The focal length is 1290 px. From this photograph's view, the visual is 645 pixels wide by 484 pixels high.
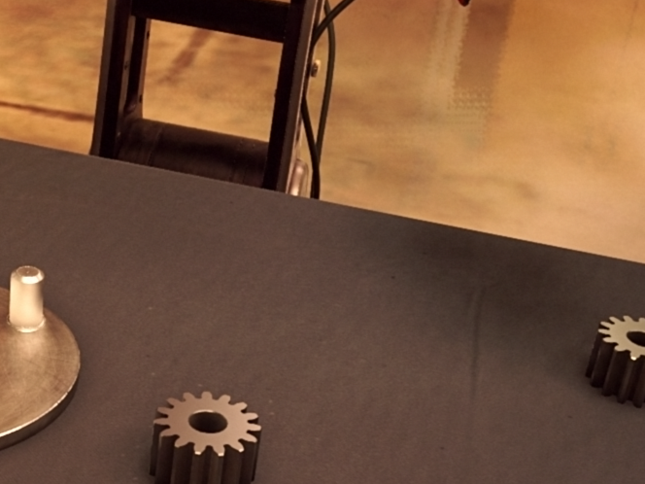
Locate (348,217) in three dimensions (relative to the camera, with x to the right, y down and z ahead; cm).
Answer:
(1.5, -1.4, 74.8)

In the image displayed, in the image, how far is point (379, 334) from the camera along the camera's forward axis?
0.633 metres

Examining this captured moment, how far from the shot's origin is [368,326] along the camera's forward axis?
639 millimetres

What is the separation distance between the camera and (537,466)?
21.79 inches

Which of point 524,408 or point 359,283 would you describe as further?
point 359,283

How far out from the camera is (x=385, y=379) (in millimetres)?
597

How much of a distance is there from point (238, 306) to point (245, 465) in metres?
0.148

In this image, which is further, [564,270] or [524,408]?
[564,270]

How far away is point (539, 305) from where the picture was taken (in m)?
0.685

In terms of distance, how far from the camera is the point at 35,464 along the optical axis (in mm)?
503

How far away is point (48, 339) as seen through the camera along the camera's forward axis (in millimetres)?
570

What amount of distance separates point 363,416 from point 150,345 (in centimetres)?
10.5

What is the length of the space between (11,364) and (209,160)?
0.552m

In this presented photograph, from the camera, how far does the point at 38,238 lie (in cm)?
67.0

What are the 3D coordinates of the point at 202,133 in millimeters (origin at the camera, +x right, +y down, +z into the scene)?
(-104, -94, 1113)

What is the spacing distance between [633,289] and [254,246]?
0.208 m

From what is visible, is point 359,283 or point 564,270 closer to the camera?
point 359,283
